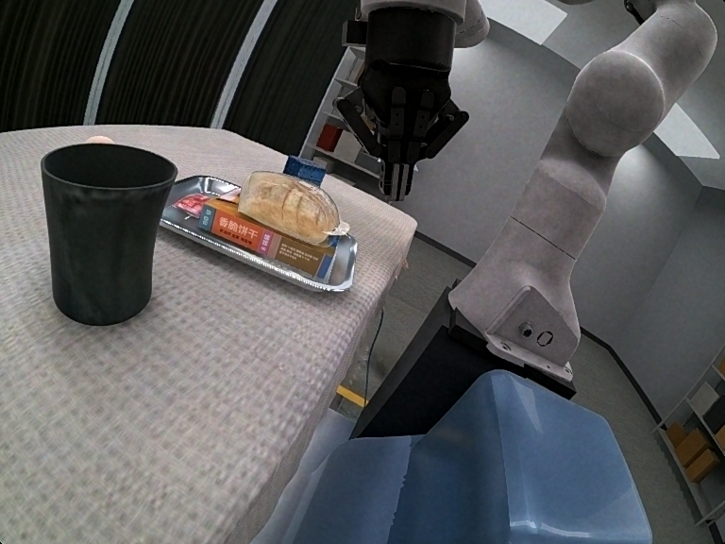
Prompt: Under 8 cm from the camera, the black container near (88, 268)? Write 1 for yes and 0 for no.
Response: 0

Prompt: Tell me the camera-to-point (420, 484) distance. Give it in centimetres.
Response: 25.0 cm

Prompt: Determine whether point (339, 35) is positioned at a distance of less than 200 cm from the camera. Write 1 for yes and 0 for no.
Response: 1

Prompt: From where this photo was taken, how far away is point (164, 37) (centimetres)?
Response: 69.1 cm

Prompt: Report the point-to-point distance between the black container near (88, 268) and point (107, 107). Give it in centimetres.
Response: 104.9 cm

